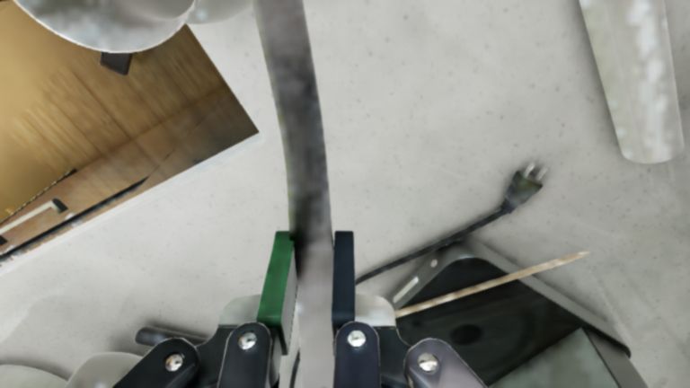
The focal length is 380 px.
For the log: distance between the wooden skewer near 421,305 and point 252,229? A string stretched from the wooden skewer near 421,305 to point 252,229 would measure 190 mm.
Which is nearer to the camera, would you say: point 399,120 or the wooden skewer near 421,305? Between point 399,120 and the wooden skewer near 421,305, the lens is nearest to point 399,120.
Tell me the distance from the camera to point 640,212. The camera's distance to point 640,212 comes out to 367 mm.
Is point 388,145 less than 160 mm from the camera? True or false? False
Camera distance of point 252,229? The distance between the lens and point 252,229 is 388 mm.
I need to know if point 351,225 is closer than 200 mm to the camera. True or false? False
